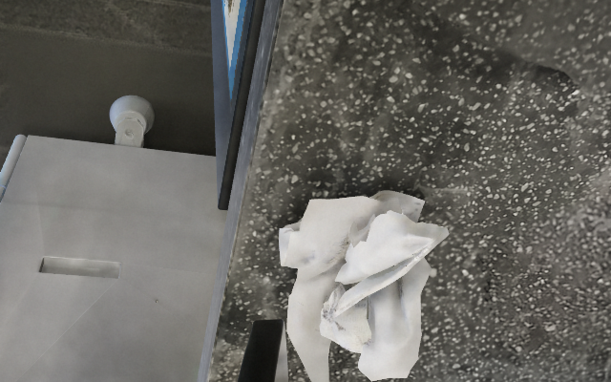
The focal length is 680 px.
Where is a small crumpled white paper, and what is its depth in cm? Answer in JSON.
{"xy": [386, 279], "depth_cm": 25.3}
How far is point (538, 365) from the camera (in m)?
0.374
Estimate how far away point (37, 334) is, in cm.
80.2
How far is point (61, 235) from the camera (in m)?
0.953
